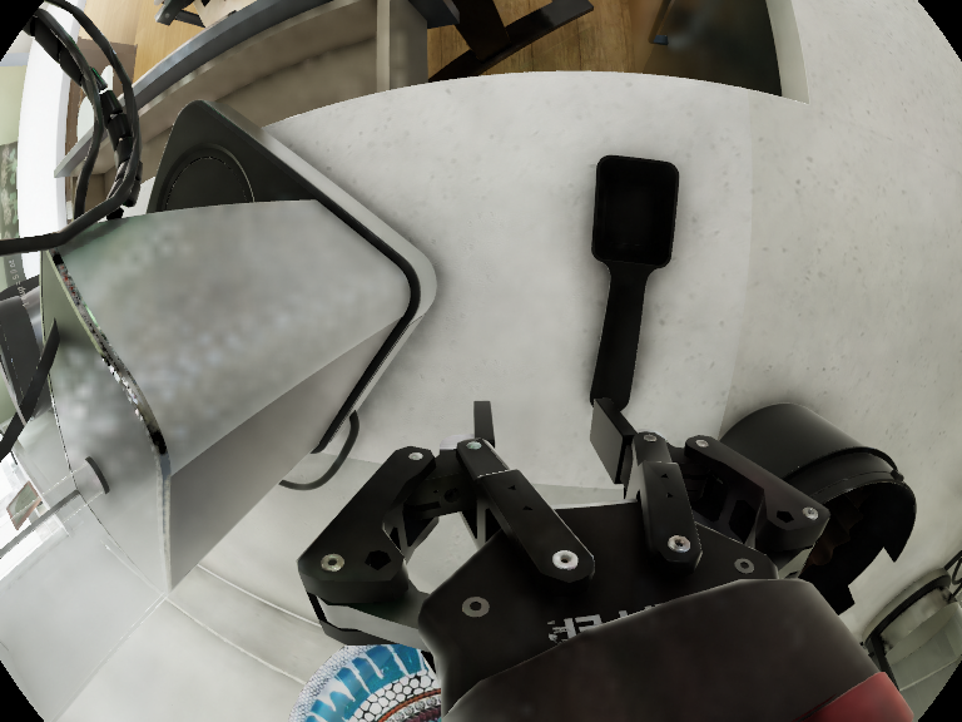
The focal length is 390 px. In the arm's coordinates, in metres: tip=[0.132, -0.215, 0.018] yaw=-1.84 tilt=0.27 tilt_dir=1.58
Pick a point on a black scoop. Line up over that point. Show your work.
Black scoop: pixel (625, 241)
Where the gripper would land: (552, 358)
Error right in the image ~ 0.037 m
Error up in the image ~ 0.075 m
Image right, in the arm's axes = (cos(yaw), sin(yaw)) = (cos(-1.84), sin(-1.84)) = (-0.266, -0.964)
Image up, in the arm's axes = (-sin(yaw), cos(yaw)) = (0.964, -0.266)
Move = error right * image right + error up * image up = 0.037 * (-0.266, -0.964) + 0.075 * (0.964, -0.266) = (0.062, -0.056) m
Goal = tip + move = (0.132, -0.215) + (0.062, -0.056) = (0.194, -0.271) m
Length of the move = sqrt(0.062**2 + (-0.056)**2) = 0.084 m
Lined up to begin with (within 0.02 m)? 0.084 >= 0.02, so no
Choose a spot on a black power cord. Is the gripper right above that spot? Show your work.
Black power cord: pixel (301, 488)
Where the gripper would land: (552, 358)
Error right in the image ~ -0.200 m
Error up in the image ~ -0.131 m
Image right, in the arm's axes = (cos(yaw), sin(yaw)) = (cos(-1.84), sin(-1.84)) = (-0.266, -0.964)
Image up, in the arm's axes = (-sin(yaw), cos(yaw)) = (0.964, -0.266)
Move = error right * image right + error up * image up = -0.200 * (-0.266, -0.964) + (-0.131) * (0.964, -0.266) = (-0.073, 0.228) m
Goal = tip + move = (0.132, -0.215) + (-0.073, 0.228) = (0.059, 0.013) m
Length of the move = sqrt((-0.073)**2 + 0.228**2) = 0.239 m
Lined up (within 0.02 m)? 0.239 >= 0.02, so no
